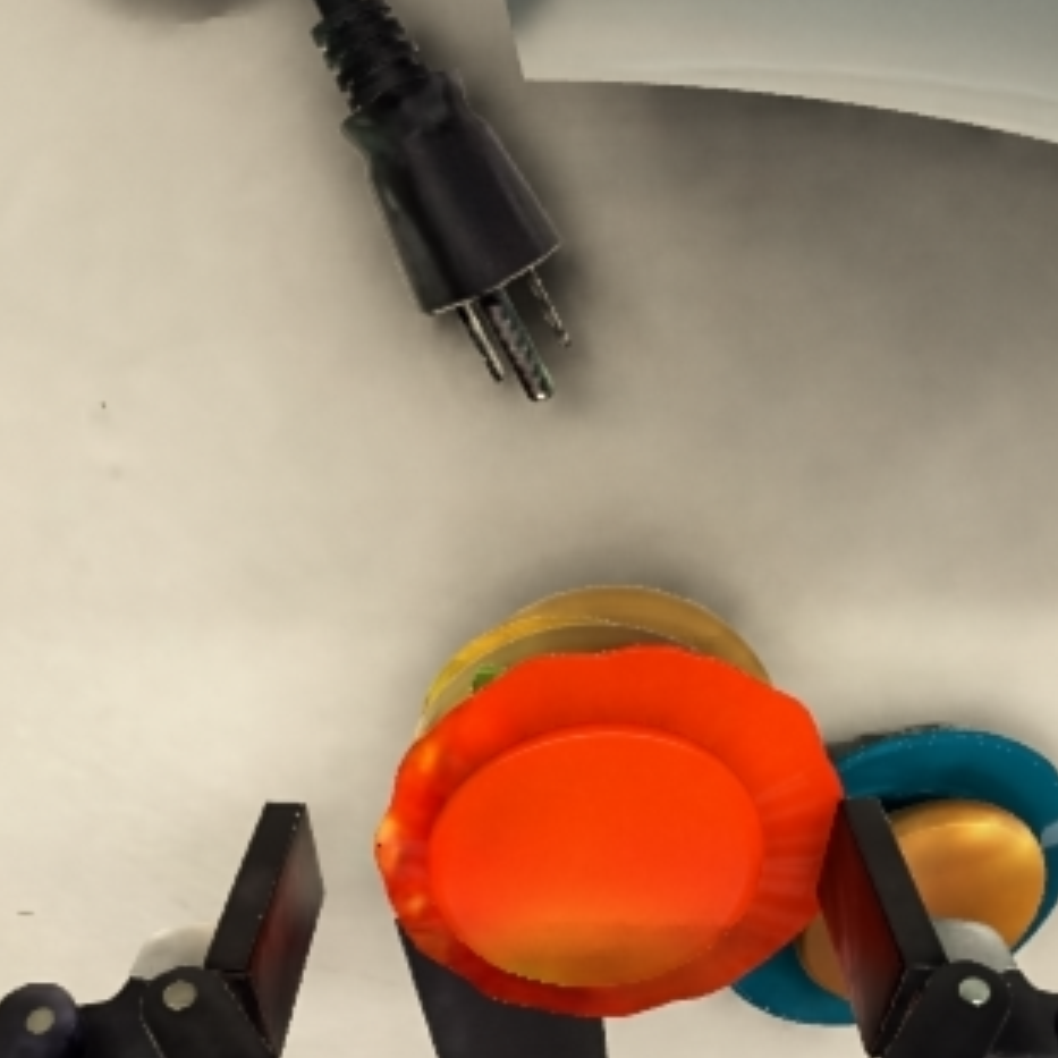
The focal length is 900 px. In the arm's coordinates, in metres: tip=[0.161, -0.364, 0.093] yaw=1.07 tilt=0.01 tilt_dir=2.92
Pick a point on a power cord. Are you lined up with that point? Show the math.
Power cord: at (447, 236)
Spot straight below the gripper: (570, 764)
Gap right in the image ≈ -0.019 m
Gap up in the image ≈ 0.092 m
Image right, in the arm's axes = (cos(yaw), sin(yaw)) = (cos(1.07), sin(1.07)) = (0.480, 0.877)
Image up, in the arm's axes = (-sin(yaw), cos(yaw)) = (-0.877, 0.480)
Move = gap right × image right + gap up × image up = -0.019 × (0.480, 0.877) + 0.092 × (-0.877, 0.480) = (-0.090, 0.027) m
New position = tip + move = (0.161, -0.364) + (-0.090, 0.027) = (0.071, -0.337) m
Length of the move = √((-0.090)² + 0.027²) = 0.094 m
Lined up (within 0.02 m)? 0.094 ≥ 0.02, so no
